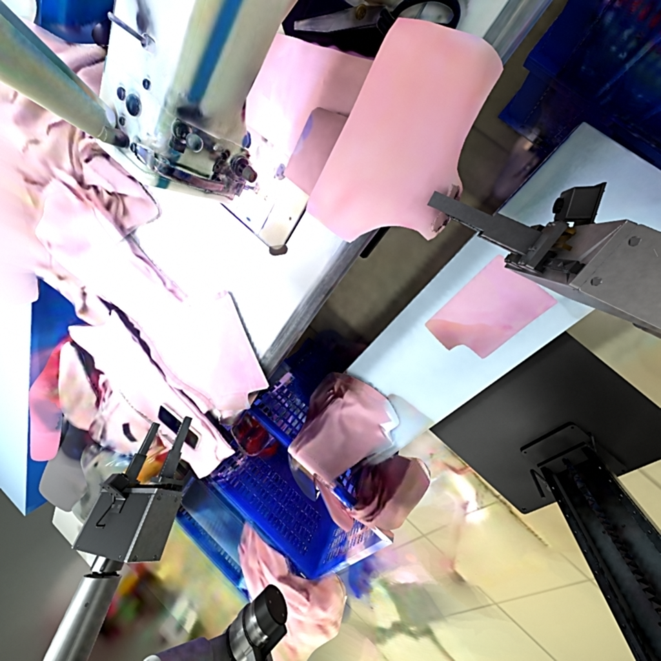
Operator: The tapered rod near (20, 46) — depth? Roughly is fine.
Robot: 0.18 metres
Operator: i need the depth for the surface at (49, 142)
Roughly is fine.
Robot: 0.53 metres
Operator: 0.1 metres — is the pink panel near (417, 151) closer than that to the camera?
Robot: No
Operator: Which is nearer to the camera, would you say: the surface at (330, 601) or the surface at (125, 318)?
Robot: The surface at (125, 318)
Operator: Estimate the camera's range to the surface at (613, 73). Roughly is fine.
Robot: 0.51 metres
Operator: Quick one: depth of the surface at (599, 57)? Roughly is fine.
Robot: 0.50 metres
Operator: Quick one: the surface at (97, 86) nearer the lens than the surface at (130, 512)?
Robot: No
